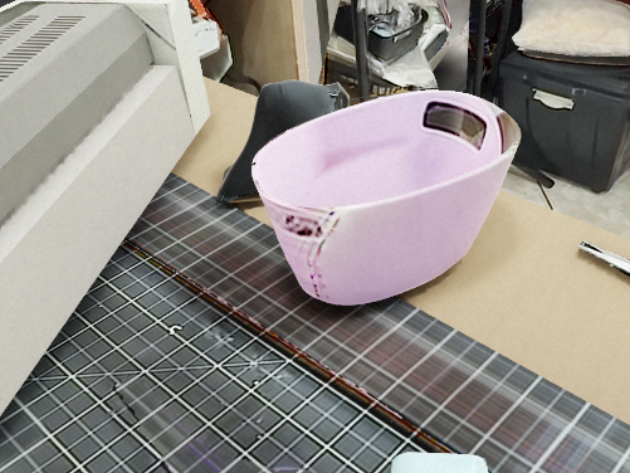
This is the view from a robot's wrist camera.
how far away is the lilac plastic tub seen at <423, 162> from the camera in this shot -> 43.5 cm
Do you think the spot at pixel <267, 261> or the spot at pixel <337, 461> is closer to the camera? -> The spot at pixel <337, 461>
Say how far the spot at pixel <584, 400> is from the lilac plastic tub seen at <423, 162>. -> 17.8 cm
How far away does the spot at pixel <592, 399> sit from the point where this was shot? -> 32.0 cm
